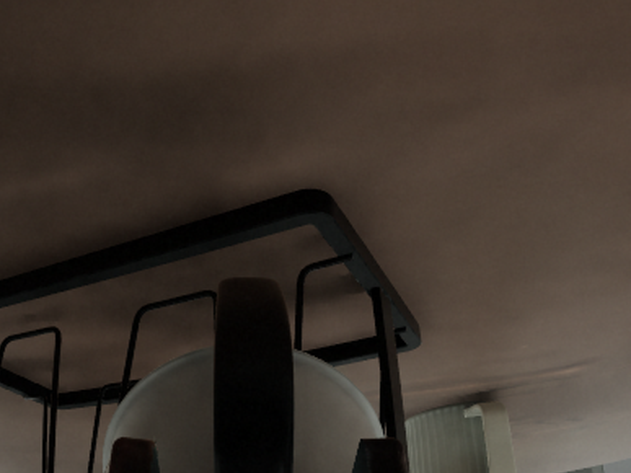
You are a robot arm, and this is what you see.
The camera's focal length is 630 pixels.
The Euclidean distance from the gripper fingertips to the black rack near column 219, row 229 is 10 centimeters.
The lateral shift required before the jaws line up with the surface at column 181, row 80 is 2 centimeters to the left.
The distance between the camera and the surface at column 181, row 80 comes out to 16 centimeters.
